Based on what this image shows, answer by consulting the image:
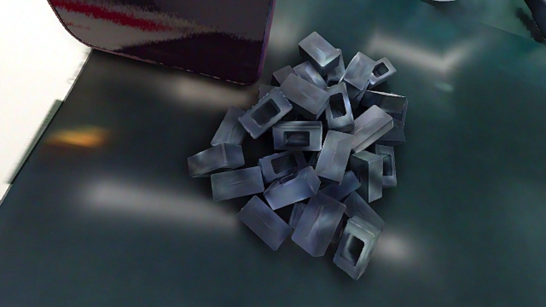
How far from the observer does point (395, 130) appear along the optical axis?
0.294ft

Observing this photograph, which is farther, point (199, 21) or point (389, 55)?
point (389, 55)

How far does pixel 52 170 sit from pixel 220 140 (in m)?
0.06

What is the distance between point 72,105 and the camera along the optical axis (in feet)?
0.26

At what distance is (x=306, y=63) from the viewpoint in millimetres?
94

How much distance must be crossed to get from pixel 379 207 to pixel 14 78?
166 millimetres

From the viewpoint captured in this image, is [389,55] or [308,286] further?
[389,55]

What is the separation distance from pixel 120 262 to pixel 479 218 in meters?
0.16

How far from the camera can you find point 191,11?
0.219 feet

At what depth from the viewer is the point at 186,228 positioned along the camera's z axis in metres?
0.07

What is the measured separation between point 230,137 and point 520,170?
0.550 feet

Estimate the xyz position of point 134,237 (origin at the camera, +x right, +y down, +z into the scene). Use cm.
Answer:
(-5.2, 3.1, 7.0)

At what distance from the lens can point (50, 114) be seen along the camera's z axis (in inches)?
2.96

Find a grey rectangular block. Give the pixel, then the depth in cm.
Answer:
[357, 240], 7.4 cm

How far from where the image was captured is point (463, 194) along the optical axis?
0.328 feet

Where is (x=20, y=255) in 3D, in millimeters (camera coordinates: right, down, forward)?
(-85, 34, 64)

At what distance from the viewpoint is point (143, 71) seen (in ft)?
0.29

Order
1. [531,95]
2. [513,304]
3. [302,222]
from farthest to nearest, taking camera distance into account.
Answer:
[531,95], [513,304], [302,222]
